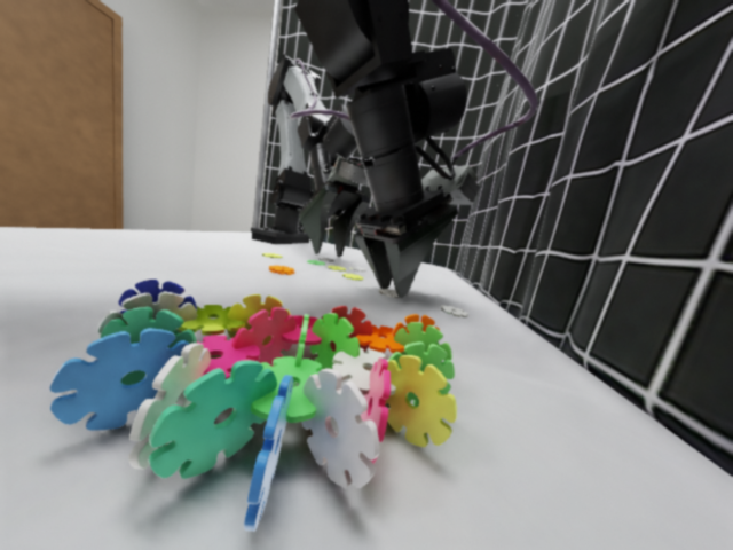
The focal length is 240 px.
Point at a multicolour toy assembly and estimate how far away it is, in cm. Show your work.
Pixel: (148, 372)
Edge pixels: (50, 384), (448, 437)
Size in pixels = sqrt((448 - 50)**2 + (437 - 384)**2) = 402 px
True size ~ 11.8 cm
Distance from the camera = focal length * true size / size in pixels = 240 * 11.8 / 402 = 7.0 cm
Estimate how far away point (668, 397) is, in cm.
13.6
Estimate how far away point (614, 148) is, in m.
0.218
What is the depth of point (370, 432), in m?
0.060
